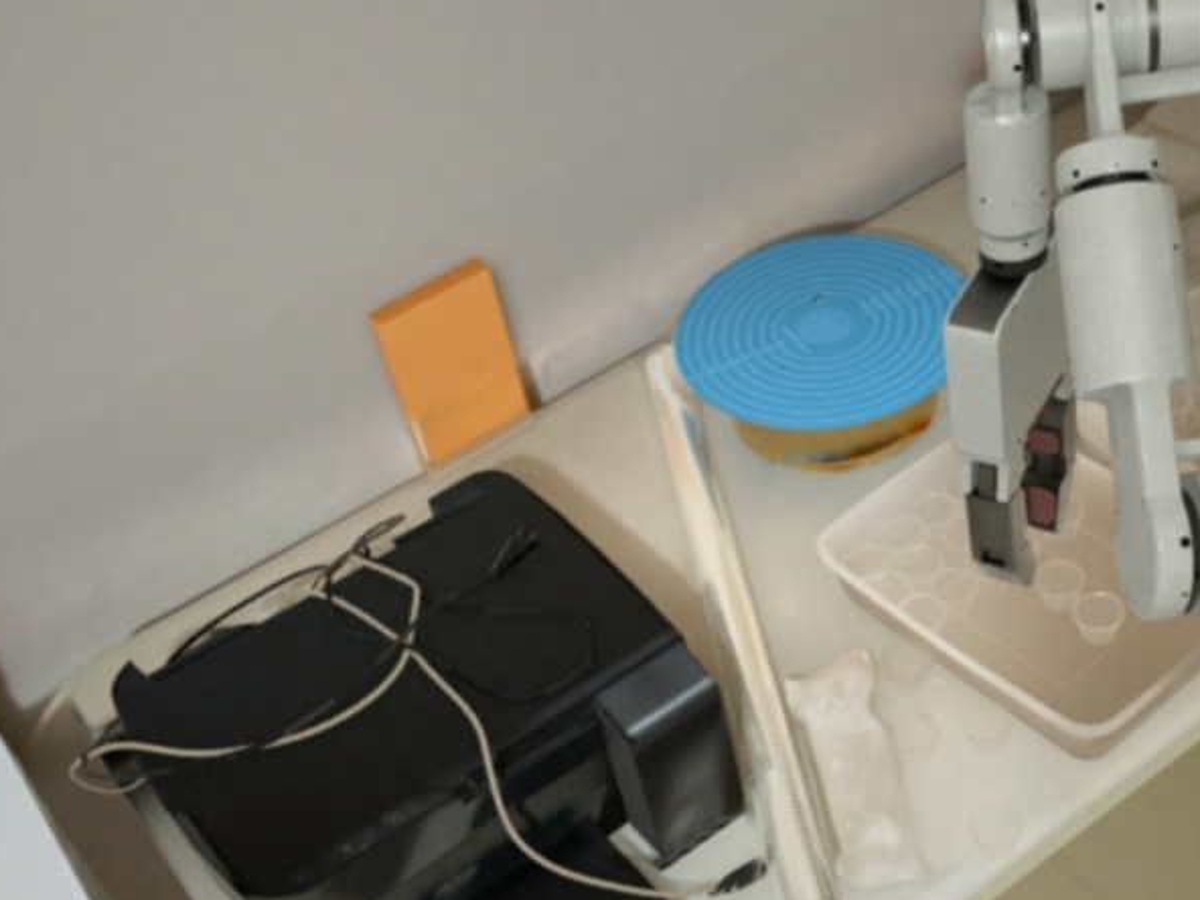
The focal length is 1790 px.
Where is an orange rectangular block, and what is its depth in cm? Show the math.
Position in the image: (444, 402)
Edges: (393, 389), (512, 346)
Apparent size = √((512 − 393)² + (389 − 346)²) = 127 px
True size ≈ 12.9 cm
Depth = focal length × true size ÷ apparent size = 1790 × 12.9 ÷ 127 = 181.8 cm
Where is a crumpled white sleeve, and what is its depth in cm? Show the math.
Position in the image: (852, 680)
Edges: (815, 783), (895, 762)
Apparent size = √((895 − 815)² + (783 − 762)²) = 83 px
True size ≈ 7.0 cm
Depth = focal length × true size ÷ apparent size = 1790 × 7.0 ÷ 83 = 151.0 cm
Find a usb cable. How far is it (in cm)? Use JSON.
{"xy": [746, 872], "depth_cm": 143.3}
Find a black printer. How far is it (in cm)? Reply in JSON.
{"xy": [410, 799], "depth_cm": 132.7}
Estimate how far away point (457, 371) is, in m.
1.794
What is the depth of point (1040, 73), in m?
1.086
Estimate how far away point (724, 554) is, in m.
1.660
